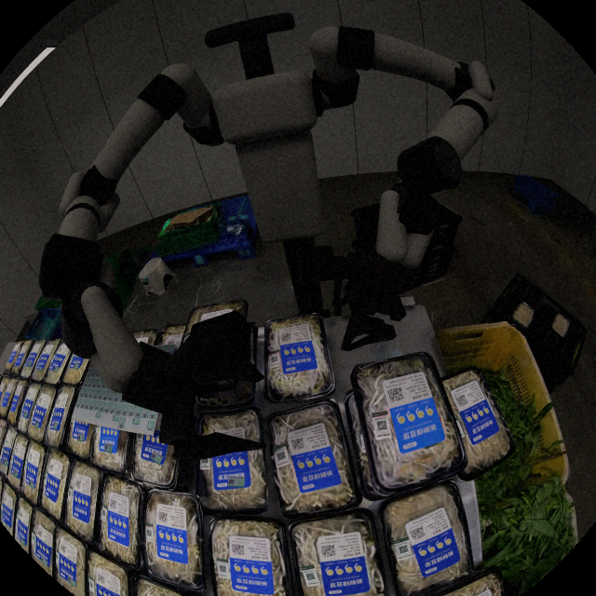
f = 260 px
**Question:** Identify the one closer to the camera: point (278, 440) or the yellow plastic basket at (494, 339). Answer in a sentence.
**Answer:** The closer one is point (278, 440).

**Question:** How far off is the sprout pack at (302, 336) from whoever took this picture? Answer in a sentence.
**Answer:** It's roughly 19 inches from the lens.

**Question:** How far would I have to move to get from the yellow plastic basket at (494, 339) to point (433, 375) in a straight line? Tell me briefly.
**Answer:** Best guess: 26 inches.

